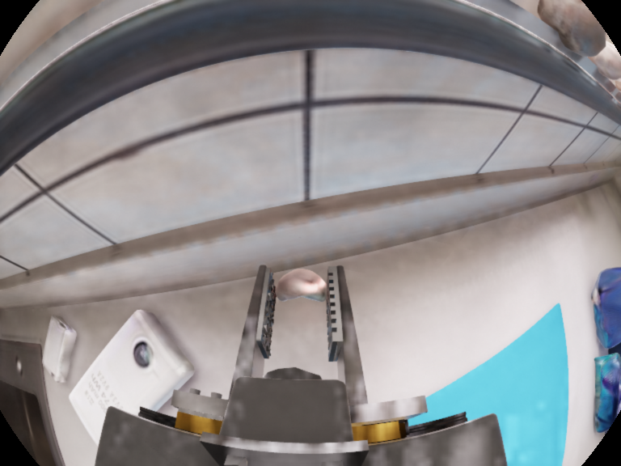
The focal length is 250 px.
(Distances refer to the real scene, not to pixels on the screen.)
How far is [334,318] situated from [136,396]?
17.7 centimetres

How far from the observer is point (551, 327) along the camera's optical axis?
16.9cm

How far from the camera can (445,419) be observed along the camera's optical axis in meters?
0.072

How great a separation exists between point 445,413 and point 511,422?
92 millimetres

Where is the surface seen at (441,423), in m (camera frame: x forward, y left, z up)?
(0.071, -0.055, -0.080)

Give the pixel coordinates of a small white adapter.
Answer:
[65, 334]

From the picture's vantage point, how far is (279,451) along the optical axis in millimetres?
27

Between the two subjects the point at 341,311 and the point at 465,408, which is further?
the point at 465,408

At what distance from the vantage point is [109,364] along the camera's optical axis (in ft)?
0.448

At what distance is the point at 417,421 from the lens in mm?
147

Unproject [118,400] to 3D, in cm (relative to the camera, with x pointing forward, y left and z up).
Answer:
(12.4, 15.7, -13.7)

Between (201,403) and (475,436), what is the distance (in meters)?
0.088

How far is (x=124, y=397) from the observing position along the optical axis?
4.98 inches

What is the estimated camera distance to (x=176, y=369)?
0.142 metres

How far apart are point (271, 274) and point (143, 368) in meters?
0.141

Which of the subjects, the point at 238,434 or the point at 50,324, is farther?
the point at 50,324

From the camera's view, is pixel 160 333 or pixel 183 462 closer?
pixel 183 462

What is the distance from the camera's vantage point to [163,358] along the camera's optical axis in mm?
144
